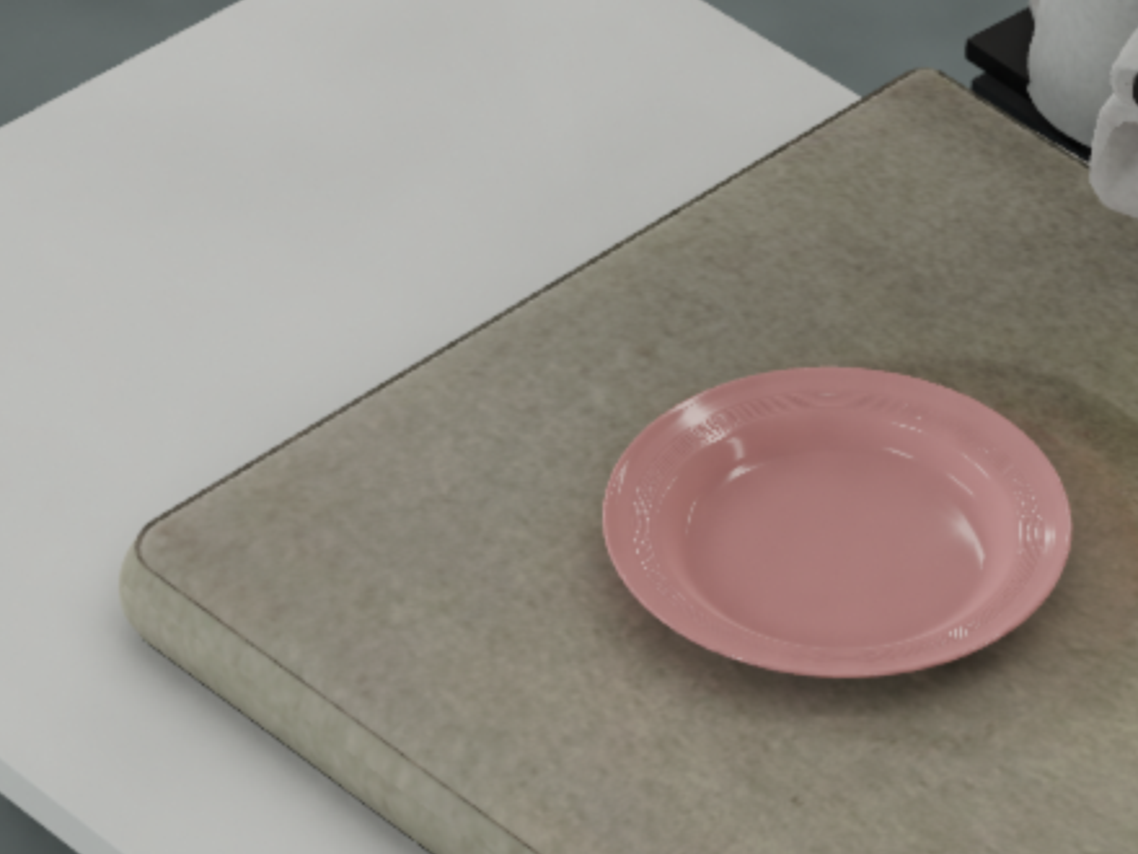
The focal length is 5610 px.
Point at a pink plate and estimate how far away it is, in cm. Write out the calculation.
Pixel: (769, 516)
Opposite edges: (602, 522), (1070, 522)
Apparent span = 1070 - 602 = 468 px
Real span ≈ 19.9 cm
Distance = focal length · real span / apparent span = 5610 · 19.9 / 468 = 238.5 cm
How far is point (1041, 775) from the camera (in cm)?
230.7
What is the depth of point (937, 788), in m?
2.298
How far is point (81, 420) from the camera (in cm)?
252.8
